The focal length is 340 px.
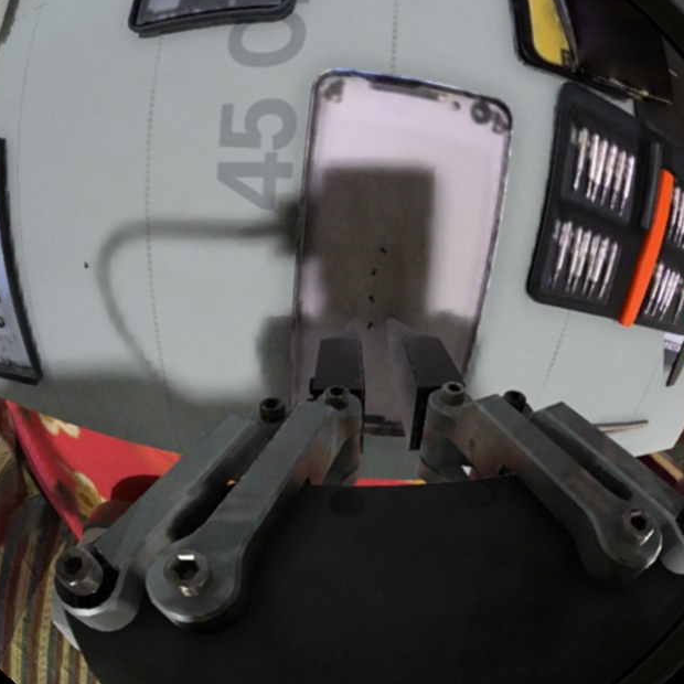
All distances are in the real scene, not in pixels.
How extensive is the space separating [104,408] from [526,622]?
0.219 meters

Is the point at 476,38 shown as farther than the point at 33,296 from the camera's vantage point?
No

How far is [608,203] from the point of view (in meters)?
0.107

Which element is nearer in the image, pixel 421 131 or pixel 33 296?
pixel 421 131

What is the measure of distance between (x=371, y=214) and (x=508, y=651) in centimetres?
12.6

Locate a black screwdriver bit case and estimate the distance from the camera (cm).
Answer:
(580, 237), 11.3 cm

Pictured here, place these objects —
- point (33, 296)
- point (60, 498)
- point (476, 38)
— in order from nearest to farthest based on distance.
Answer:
point (476, 38) → point (33, 296) → point (60, 498)

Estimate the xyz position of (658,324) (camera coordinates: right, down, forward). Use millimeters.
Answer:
(183, -5, 136)

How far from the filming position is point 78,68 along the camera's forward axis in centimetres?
8.6

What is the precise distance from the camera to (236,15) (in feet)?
0.262

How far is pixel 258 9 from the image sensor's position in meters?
0.078

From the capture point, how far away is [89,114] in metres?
0.098

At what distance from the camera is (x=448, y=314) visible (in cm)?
13.7

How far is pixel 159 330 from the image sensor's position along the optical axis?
145 millimetres

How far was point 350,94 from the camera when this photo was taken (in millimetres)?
99

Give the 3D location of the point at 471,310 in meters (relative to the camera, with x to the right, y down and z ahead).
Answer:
(0.055, -0.013, 0.135)

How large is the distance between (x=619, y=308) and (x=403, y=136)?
13.6 cm

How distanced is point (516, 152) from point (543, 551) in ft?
0.441

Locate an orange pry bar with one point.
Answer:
[639, 290]
